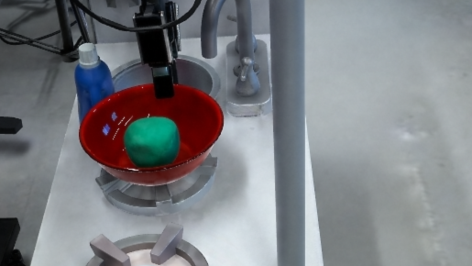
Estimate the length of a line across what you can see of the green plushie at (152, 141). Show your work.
Physical span ~ 6.0 cm
Edge pixels: (124, 146), (179, 137)
Span in pixels = sqrt((179 - 124)**2 + (146 - 137)**2) = 56 px
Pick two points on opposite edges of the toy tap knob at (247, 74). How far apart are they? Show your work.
Physical span ~ 5.2 cm
Edge pixels: (247, 56), (247, 96)
Span in pixels = 96 - 56 = 40 px
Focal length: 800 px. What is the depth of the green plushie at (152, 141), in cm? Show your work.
Depth = focal length * physical span / span in pixels = 800 * 6.0 / 56 = 85.7 cm
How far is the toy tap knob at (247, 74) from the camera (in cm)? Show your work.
Depth = focal length * physical span / span in pixels = 800 * 5.2 / 40 = 104.0 cm
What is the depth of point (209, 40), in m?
0.937
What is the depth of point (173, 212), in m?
0.875
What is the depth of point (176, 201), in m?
0.872
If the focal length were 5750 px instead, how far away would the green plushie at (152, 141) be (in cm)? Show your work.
Depth = focal length * physical span / span in pixels = 5750 * 6.0 / 56 = 616.1 cm
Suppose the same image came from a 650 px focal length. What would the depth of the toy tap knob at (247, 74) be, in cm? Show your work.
Depth = focal length * physical span / span in pixels = 650 * 5.2 / 40 = 84.5 cm
